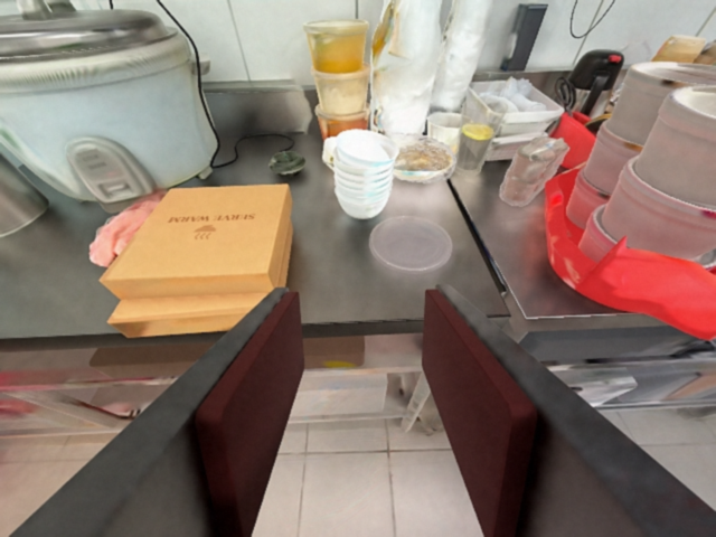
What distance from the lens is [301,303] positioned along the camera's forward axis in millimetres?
400

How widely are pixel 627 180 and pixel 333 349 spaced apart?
501 mm

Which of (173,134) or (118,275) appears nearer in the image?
(118,275)

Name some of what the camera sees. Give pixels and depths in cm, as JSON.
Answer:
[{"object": "clear plastic lid", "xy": [405, 235], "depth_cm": 49.6}, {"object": "small white bowl", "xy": [349, 150], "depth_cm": 49.2}, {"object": "brown takeout box", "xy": [207, 250], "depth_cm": 36.2}, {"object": "plastic bag", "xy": [679, 305], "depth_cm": 31.3}]

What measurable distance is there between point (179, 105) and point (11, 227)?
1.305 ft

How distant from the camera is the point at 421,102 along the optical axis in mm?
643

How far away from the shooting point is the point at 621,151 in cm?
39.8

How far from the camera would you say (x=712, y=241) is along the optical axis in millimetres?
300

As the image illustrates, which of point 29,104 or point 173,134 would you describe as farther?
point 173,134

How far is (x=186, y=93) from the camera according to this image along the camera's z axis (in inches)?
21.04

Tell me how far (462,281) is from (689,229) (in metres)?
0.25

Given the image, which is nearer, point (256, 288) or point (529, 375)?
point (529, 375)

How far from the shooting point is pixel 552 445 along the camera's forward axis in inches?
1.11

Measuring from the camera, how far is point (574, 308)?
38.7 cm

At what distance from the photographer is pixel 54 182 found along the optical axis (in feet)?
1.68

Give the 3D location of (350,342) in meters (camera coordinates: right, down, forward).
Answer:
(-0.014, 0.147, 0.530)

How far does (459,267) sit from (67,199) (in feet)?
2.77

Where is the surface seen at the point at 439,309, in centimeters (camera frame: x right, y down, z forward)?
(1.8, 0.9, 5.8)
